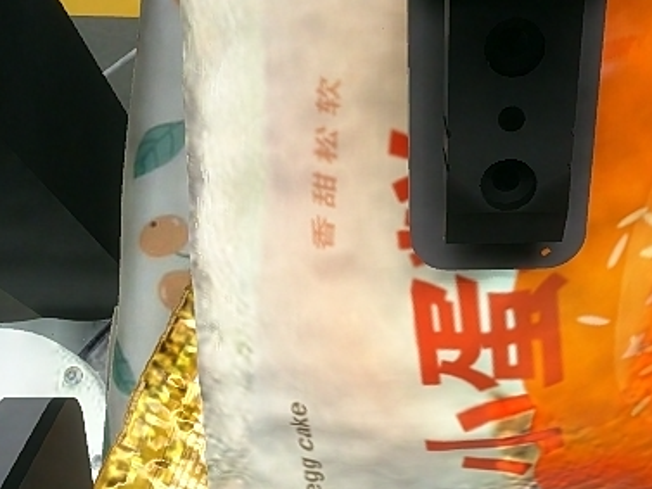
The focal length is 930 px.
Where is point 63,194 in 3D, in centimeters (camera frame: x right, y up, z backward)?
(-19.6, 3.8, -71.0)

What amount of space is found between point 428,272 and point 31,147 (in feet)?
1.877

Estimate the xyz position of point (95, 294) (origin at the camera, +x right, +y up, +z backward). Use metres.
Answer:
(-0.231, -0.050, -0.956)

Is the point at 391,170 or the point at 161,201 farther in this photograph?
the point at 161,201

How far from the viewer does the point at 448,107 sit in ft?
0.331

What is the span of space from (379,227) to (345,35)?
0.083 feet

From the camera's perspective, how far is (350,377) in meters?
0.136

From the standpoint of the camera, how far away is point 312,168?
0.124 metres

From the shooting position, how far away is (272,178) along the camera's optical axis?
0.422ft

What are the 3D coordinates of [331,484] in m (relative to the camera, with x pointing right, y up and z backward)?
(0.001, -0.040, -0.158)

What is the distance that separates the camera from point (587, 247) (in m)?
0.118

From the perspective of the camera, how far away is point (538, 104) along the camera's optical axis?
100 mm

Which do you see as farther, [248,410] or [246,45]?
[248,410]

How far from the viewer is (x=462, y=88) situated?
0.100 metres

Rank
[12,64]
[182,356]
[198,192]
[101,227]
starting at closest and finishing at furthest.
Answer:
1. [198,192]
2. [182,356]
3. [12,64]
4. [101,227]

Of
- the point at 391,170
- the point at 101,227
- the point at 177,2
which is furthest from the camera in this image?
the point at 101,227

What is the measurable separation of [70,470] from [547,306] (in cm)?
6.3

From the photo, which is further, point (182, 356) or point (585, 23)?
point (182, 356)

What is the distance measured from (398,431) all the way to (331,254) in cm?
3.1

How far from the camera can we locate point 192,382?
38.2 centimetres

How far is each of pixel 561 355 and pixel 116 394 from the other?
0.337 meters

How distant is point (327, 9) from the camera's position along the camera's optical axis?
118 millimetres

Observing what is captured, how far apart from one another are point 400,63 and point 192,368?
0.285 meters
